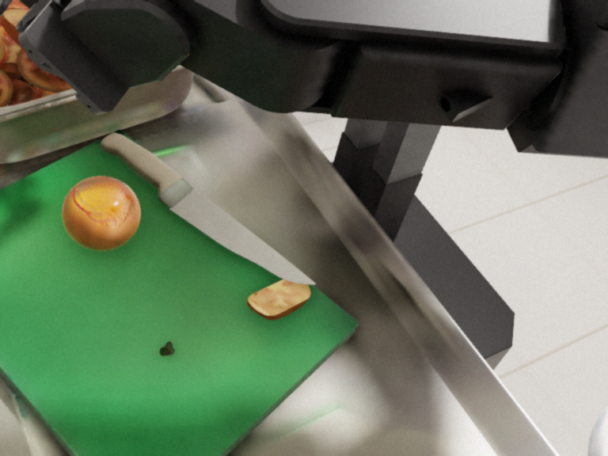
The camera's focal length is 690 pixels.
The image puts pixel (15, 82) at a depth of 70.0 cm.
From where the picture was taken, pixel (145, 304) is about 58.3 cm away.
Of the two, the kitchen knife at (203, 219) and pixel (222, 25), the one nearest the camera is pixel (222, 25).
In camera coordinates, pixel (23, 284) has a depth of 57.4 cm.
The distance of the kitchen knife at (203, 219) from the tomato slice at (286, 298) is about 11.4 cm.
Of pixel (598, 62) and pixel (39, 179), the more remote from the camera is pixel (39, 179).
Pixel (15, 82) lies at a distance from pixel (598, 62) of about 57.7 cm.
